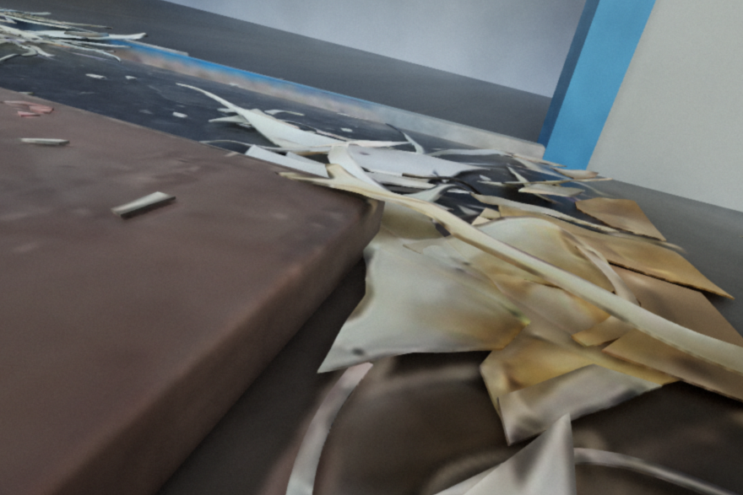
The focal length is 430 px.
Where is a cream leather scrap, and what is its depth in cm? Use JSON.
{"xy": [404, 305], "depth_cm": 18.6}
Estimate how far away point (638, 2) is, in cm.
49.5
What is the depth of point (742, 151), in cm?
55.8
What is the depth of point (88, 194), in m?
0.165
